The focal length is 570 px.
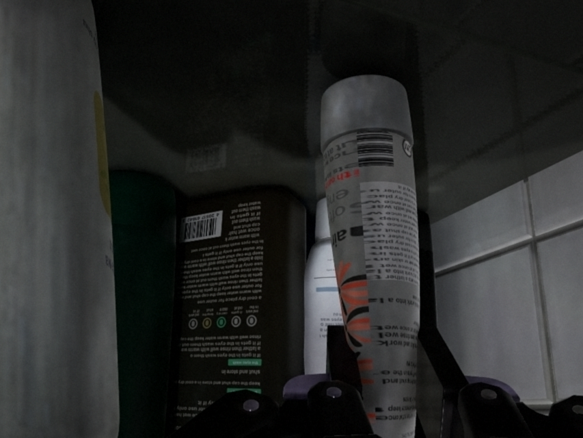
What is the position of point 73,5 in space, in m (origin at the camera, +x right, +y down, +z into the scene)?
(-0.052, -0.051, 0.135)

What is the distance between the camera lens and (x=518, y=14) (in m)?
0.18

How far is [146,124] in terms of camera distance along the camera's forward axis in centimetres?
22.5

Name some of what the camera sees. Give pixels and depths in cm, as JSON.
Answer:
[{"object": "white tube", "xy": [359, 235], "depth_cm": 16.1}]

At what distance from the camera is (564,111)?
210mm

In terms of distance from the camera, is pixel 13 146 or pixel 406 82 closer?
pixel 13 146

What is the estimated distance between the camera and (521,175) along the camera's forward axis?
10.41 inches

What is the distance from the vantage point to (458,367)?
0.14 meters

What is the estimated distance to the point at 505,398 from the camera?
0.407 feet

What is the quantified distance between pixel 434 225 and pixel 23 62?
0.851 ft

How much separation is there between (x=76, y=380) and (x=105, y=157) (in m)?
0.06

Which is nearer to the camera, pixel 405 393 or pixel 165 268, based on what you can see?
pixel 405 393

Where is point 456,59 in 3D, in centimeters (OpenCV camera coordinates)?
(5.3, -5.1, 18.1)

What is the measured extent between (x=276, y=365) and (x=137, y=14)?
156 millimetres

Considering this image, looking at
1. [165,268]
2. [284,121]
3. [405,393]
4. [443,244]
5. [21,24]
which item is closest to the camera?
[21,24]

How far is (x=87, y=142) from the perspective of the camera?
127mm

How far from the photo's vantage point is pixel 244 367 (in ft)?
0.83

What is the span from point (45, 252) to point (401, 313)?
92 mm
